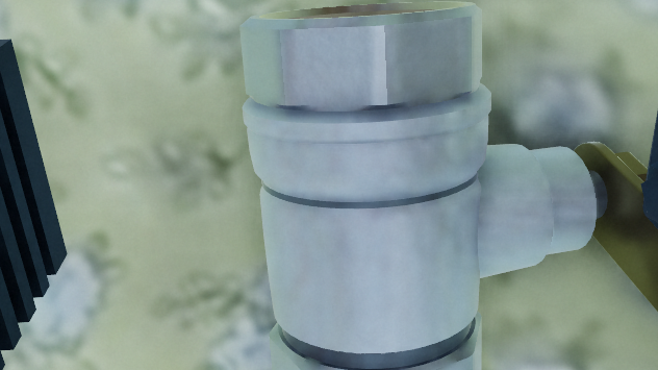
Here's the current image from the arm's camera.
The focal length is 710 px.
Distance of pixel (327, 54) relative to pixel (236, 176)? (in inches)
I get 1.9 in.
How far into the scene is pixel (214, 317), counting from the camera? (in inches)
About 5.8 in from the camera.
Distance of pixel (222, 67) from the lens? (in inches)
Roughly 5.2 in from the viewpoint.
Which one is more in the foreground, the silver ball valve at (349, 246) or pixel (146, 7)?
The silver ball valve at (349, 246), by the look of it.
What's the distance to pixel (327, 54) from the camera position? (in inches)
Roughly 3.8 in.
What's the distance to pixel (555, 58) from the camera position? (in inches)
It's roughly 5.2 in from the lens.
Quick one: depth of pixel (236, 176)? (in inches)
5.4 in.
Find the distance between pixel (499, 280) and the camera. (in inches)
Depth: 5.7 in.
